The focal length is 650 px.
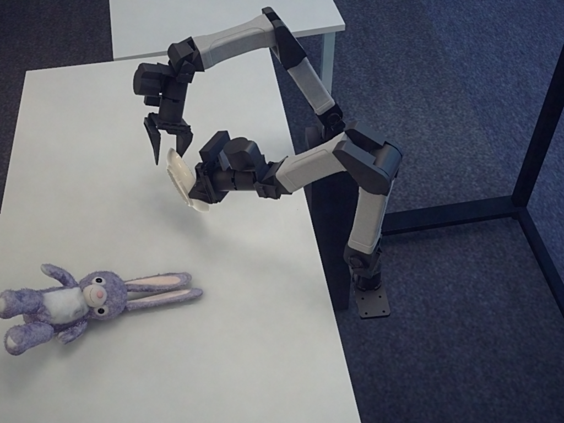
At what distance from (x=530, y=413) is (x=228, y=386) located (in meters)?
1.21

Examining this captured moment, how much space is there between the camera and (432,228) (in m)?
2.65

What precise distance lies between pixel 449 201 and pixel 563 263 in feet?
1.67

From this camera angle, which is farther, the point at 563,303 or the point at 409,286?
the point at 409,286

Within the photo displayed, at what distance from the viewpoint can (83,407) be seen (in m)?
1.35

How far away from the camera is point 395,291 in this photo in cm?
244.7

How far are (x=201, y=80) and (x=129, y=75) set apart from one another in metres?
0.24

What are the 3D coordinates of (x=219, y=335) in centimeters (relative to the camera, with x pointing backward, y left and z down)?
(-145.2, 13.9, 27.6)

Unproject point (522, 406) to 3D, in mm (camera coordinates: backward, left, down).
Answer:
(-2131, -784, 635)

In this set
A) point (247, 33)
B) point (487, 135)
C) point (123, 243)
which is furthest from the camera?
point (487, 135)

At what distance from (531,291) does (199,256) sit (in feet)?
4.63

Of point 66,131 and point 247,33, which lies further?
point 66,131

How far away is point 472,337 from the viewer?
230.7 centimetres

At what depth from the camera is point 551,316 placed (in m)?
2.35

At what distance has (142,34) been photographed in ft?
7.42

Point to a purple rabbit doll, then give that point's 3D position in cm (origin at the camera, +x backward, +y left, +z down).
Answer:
[94,302], at (-141.2, 40.5, 19.7)

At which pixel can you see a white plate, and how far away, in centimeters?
[186,178], 152.7 centimeters

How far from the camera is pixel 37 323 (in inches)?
53.64

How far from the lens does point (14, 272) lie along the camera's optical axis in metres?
1.59
